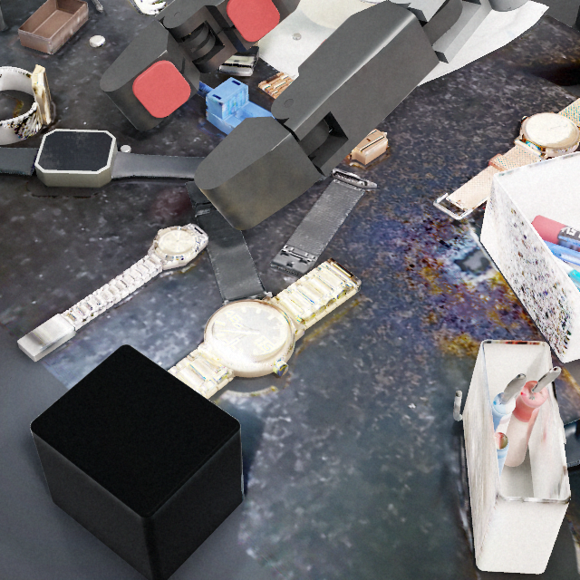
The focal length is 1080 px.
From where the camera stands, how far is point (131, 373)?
0.493 m

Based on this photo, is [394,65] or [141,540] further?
[394,65]

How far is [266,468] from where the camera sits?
1.756ft

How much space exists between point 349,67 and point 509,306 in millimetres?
163

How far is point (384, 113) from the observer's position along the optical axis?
22.89 inches

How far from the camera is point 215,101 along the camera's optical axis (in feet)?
2.267

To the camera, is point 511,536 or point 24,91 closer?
point 511,536

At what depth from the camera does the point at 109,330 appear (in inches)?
23.34

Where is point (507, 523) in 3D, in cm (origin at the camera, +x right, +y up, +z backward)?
(9.4, -10.1, -46.5)

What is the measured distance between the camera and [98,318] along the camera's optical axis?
59.8 cm

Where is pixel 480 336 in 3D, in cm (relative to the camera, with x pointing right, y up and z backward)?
(10.5, -2.6, -59.2)

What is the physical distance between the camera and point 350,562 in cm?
50.2

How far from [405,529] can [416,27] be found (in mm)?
256

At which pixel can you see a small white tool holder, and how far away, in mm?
[508,525], 466 mm

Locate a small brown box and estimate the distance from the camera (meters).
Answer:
[48, 34], 0.769 meters

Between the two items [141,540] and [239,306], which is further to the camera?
[239,306]

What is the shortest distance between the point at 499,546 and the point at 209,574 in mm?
133

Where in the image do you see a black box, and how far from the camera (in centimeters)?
(188,480), 45.8 centimeters

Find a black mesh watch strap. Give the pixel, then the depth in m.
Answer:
[343,201], 0.658 m

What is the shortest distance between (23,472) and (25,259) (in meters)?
0.146

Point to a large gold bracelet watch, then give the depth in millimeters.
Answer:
(270, 333), 577 millimeters

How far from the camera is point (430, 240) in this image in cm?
64.0

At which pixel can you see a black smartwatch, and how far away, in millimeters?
(55, 164), 661 millimeters
